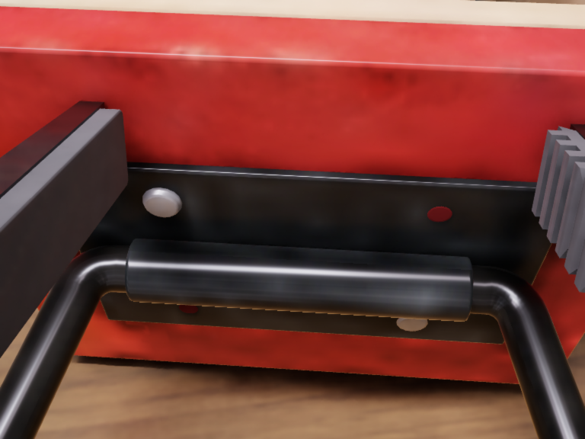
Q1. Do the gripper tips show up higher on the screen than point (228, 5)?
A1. No.

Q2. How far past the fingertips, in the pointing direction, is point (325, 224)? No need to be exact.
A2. Approx. 1 cm.

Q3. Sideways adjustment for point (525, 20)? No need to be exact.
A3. 3 cm to the right.

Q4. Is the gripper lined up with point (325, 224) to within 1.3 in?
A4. Yes.

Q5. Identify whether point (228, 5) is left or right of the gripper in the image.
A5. Left.

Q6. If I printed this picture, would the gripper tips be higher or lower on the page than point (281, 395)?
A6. Higher.

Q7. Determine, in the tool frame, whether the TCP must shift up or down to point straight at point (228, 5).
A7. Up.

